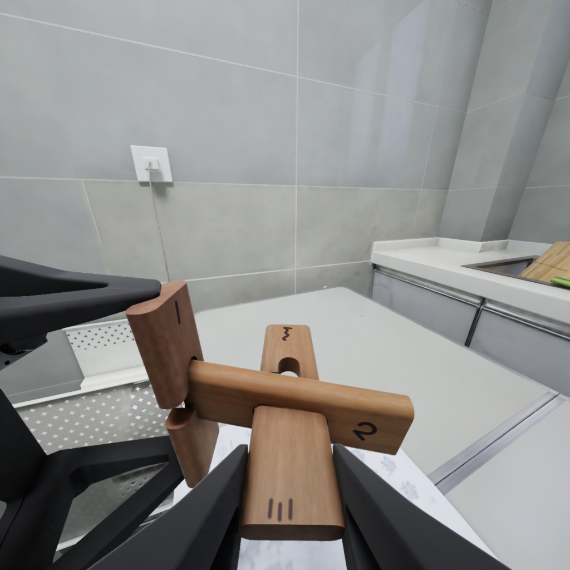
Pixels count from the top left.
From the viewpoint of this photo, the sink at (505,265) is 73.7 centimetres away.
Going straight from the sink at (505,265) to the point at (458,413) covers 69.2 centimetres.
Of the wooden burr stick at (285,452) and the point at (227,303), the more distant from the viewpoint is the point at (227,303).
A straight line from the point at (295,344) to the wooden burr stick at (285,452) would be 5.4 centimetres long.
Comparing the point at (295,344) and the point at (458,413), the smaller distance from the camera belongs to the point at (295,344).
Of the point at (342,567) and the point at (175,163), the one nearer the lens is the point at (342,567).
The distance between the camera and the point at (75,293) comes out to 6.3 centimetres.
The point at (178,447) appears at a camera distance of 8.5 centimetres.
